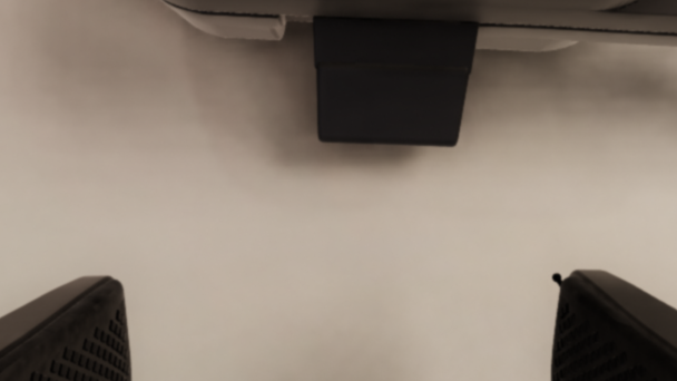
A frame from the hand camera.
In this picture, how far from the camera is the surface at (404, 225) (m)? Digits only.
0.14
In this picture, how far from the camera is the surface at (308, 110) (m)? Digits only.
0.14
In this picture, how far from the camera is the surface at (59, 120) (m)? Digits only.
0.14
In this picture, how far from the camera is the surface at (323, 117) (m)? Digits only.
0.12
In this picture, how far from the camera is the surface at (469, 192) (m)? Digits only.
0.14
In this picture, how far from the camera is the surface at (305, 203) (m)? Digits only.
0.14
